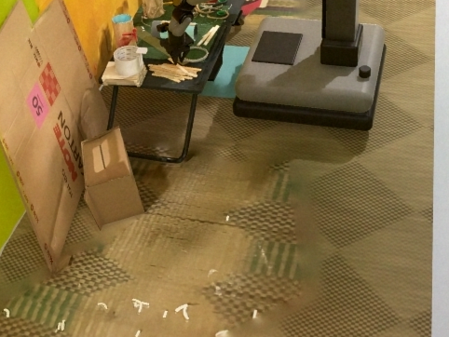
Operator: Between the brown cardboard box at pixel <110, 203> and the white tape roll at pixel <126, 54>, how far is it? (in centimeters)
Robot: Approx. 57 centimeters
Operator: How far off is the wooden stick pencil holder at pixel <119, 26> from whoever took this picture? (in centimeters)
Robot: Approx. 284 centimeters
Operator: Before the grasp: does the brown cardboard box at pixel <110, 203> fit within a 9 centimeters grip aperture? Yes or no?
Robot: No
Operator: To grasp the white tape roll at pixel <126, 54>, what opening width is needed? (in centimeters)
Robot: Approx. 9 centimeters
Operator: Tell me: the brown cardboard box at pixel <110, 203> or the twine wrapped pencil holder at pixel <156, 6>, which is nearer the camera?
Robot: The brown cardboard box
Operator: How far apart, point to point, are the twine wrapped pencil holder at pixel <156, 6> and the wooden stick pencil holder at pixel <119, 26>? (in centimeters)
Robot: Approx. 28 centimeters
